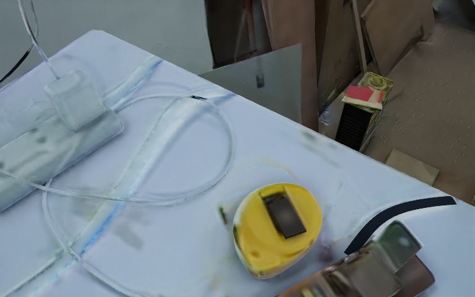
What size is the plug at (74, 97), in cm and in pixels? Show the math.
True span: about 4.5 cm
Endpoints: (62, 76), (89, 122)
Span in pixels = sqrt((89 - 62)^2 + (122 - 76)^2) = 53 px
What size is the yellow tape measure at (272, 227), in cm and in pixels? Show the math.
True span: about 6.7 cm
Endpoints: (236, 252), (316, 199)
Span in pixels = sqrt((316 - 236)^2 + (252 - 199)^2) = 96 px
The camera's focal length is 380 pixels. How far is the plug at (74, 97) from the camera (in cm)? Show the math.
Depth = focal length * true span / span in pixels = 380 * 4.5 / 53 = 32.3 cm
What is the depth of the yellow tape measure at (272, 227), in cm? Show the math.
Depth = focal length * true span / span in pixels = 380 * 6.7 / 96 = 26.5 cm
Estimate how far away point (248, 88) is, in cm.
94.4
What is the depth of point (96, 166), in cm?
33.6
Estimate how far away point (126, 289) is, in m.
0.27
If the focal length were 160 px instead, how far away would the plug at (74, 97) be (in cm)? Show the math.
Depth = focal length * true span / span in pixels = 160 * 4.5 / 53 = 13.6 cm
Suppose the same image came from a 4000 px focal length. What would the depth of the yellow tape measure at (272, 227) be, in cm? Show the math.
Depth = focal length * true span / span in pixels = 4000 * 6.7 / 96 = 279.2 cm
